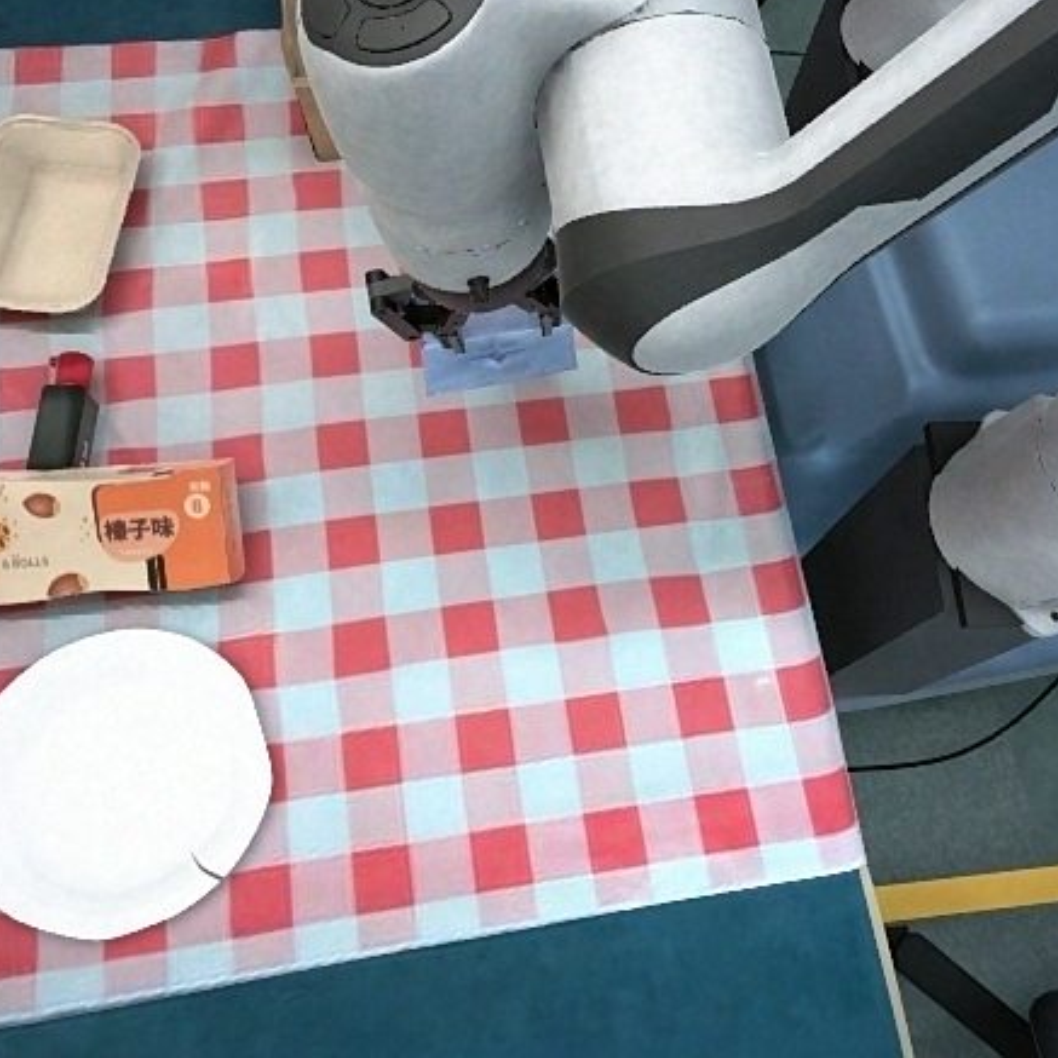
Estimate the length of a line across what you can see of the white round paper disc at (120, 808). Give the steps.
Actual size ≈ 19.9 cm
Edge pixels: (66, 646), (158, 922)
Size in pixels = √((158 - 66)² + (922 - 646)²) = 291 px
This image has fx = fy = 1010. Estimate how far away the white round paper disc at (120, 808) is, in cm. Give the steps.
Depth = focal length · actual size / size in pixels = 1010 · 19.9 / 291 = 69.1 cm
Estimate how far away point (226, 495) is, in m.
0.71
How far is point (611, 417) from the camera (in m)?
0.82
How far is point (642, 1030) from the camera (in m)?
0.67
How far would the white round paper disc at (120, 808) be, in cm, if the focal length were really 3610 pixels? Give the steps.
Depth = focal length · actual size / size in pixels = 3610 · 19.9 / 291 = 246.9 cm
